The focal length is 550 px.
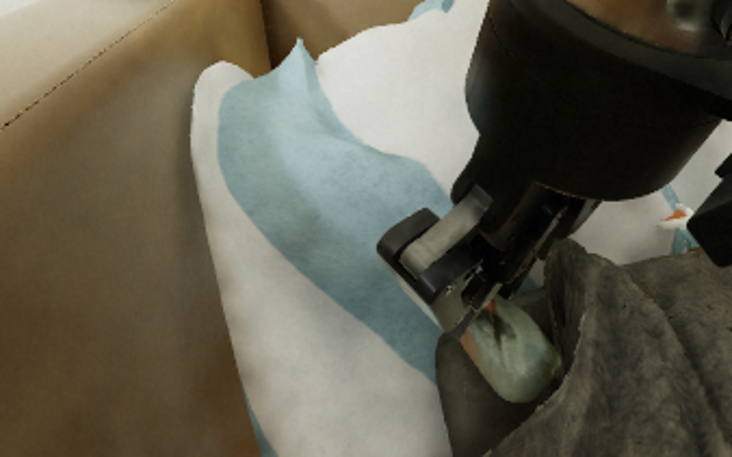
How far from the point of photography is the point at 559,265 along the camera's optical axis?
277 millimetres

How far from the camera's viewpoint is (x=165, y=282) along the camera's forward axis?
8.73 inches

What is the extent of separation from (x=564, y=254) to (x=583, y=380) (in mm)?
63

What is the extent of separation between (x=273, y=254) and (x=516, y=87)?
14.2 cm

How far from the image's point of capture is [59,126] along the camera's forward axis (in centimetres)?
16.7

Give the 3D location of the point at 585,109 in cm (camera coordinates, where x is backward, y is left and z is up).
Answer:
(-12.9, -5.5, 2.9)

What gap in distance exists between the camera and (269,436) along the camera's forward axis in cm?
22.9

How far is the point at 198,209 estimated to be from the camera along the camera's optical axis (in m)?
0.27

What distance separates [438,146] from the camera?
246mm

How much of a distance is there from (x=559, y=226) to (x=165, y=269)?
0.16m

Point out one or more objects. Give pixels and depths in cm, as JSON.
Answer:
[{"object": "small green cloth", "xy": [494, 332], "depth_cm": 25.3}]

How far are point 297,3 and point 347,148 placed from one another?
0.31 meters

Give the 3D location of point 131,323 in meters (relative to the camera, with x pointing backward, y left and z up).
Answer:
(-0.189, 0.073, -0.030)

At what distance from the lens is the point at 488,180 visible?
6.51 inches

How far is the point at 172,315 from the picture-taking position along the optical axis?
8.84 inches
